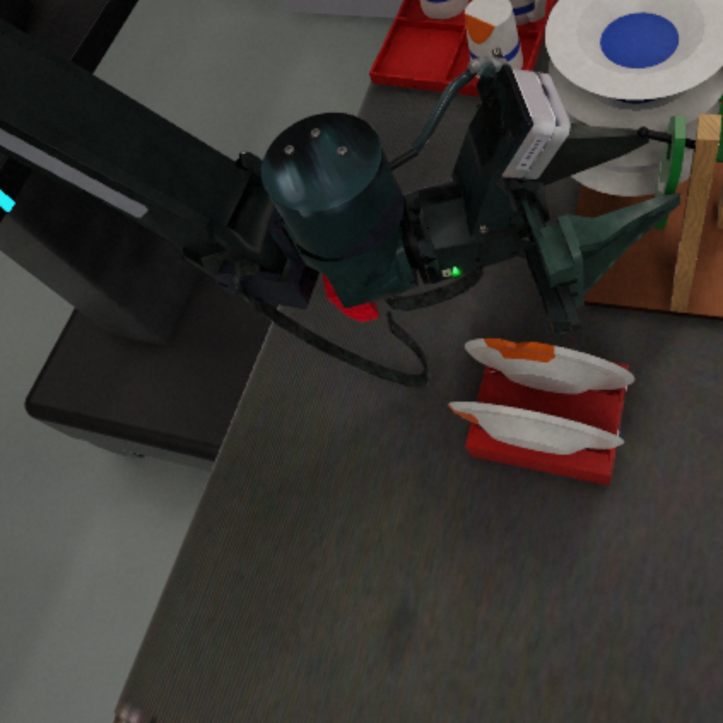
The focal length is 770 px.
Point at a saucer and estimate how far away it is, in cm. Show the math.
Position in the image: (537, 436)
Edge pixels: (454, 412), (609, 448)
Apparent span = √((609 − 454)² + (448 − 412)²) = 159 px
Physical span ≈ 10.6 cm
Distance from the camera = focal length × physical span ÷ apparent span = 770 × 10.6 ÷ 159 = 51.3 cm
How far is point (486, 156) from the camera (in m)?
0.395
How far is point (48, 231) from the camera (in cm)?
109.4
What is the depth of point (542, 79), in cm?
38.7
